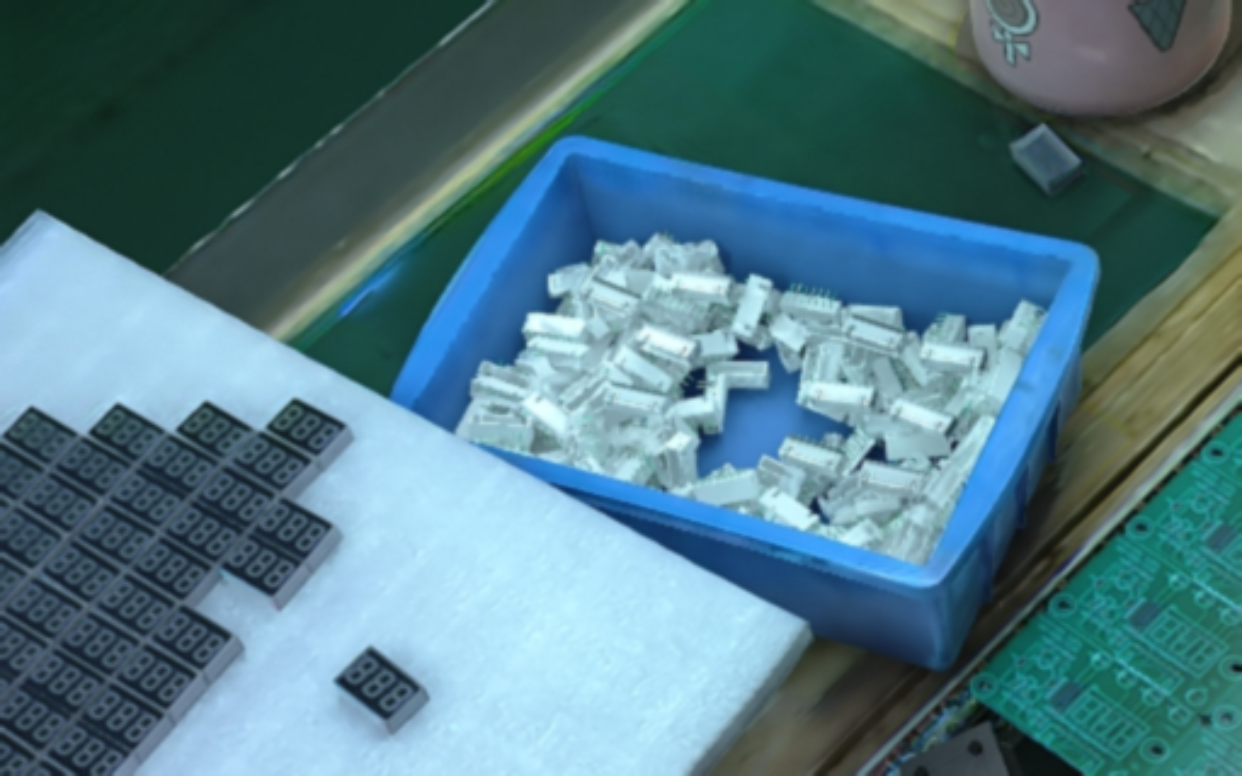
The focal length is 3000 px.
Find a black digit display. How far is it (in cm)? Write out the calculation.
Pixel: (396, 704)
Opposite edges: (349, 664), (412, 715)
Span in pixels = sqrt((412 - 349)**2 + (715 - 664)**2) = 81 px
Real span ~ 2.4 cm
Depth = focal length * real span / span in pixels = 3000 * 2.4 / 81 = 88.9 cm
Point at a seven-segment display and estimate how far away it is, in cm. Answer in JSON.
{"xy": [76, 740], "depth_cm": 85.1}
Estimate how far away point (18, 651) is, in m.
0.875
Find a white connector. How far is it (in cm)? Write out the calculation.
Pixel: (631, 306)
Opposite edges: (585, 288), (642, 310)
Span in pixels = sqrt((642 - 585)**2 + (310 - 288)**2) = 61 px
Real span ~ 2.1 cm
Depth = focal length * real span / span in pixels = 3000 * 2.1 / 61 = 103.3 cm
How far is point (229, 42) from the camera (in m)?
2.242
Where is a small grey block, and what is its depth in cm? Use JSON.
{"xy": [1056, 173], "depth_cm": 101.4}
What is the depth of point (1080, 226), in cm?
100.7
